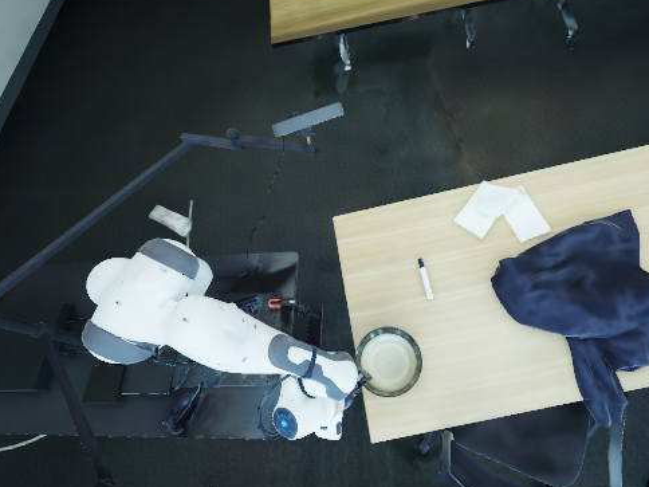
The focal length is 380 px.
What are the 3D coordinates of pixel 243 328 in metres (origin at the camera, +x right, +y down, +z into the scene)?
(-0.137, 0.146, 0.680)

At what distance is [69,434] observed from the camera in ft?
4.353

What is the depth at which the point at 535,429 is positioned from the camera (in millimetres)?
1207

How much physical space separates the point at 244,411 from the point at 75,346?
653 millimetres

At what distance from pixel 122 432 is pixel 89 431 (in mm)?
236

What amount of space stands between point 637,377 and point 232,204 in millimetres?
2191

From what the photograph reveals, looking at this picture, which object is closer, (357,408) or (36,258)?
(36,258)

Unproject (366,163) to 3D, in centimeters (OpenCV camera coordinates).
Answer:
(28.3, -52.1, 241.2)

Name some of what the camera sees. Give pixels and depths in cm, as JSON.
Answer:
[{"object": "bowl", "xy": [398, 366], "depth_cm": 114.0}, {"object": "dark blue jacket", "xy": [596, 282], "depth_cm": 106.5}, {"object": "paper towel", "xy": [469, 218], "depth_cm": 129.5}]

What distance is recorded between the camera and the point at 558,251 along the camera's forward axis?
1.136 m

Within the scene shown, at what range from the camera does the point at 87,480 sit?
1.963 meters

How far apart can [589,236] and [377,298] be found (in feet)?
2.338

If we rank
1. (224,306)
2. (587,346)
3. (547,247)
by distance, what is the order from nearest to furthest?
1. (224,306)
2. (587,346)
3. (547,247)

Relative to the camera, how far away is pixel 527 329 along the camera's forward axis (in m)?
1.111

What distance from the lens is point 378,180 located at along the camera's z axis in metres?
2.335

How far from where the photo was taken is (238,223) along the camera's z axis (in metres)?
2.426

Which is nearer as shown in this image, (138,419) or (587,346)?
(587,346)

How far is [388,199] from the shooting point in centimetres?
226.3
